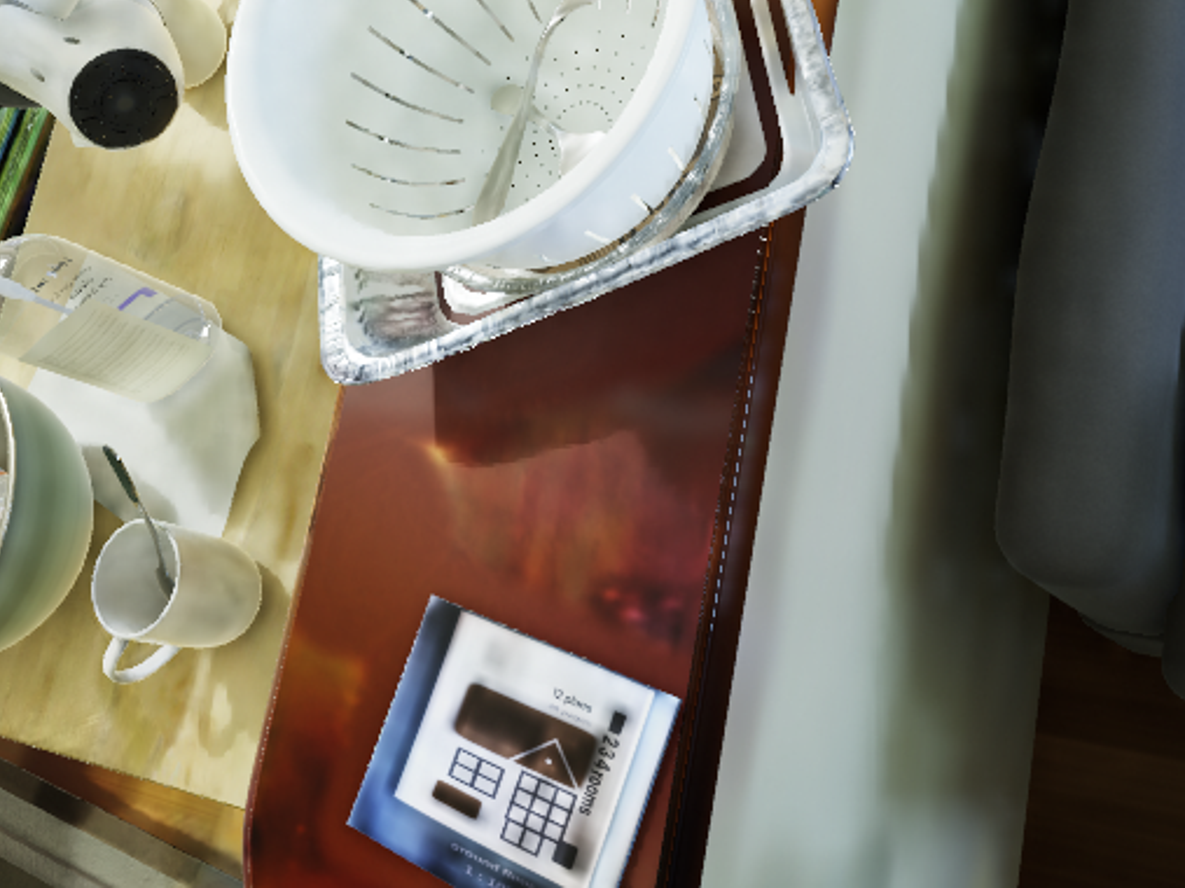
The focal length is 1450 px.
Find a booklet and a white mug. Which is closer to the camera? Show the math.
Booklet: at (470, 713), depth ~ 77.0 cm
White mug: at (192, 611), depth ~ 99.7 cm
Compare the depths: 77.0 < 99.7
Answer: booklet
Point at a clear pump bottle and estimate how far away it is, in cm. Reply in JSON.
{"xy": [75, 290], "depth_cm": 103.2}
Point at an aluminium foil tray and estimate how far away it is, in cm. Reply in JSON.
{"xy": [379, 347], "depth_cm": 82.1}
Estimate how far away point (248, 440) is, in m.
1.10
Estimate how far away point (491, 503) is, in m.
0.81
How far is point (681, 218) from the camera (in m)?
0.78
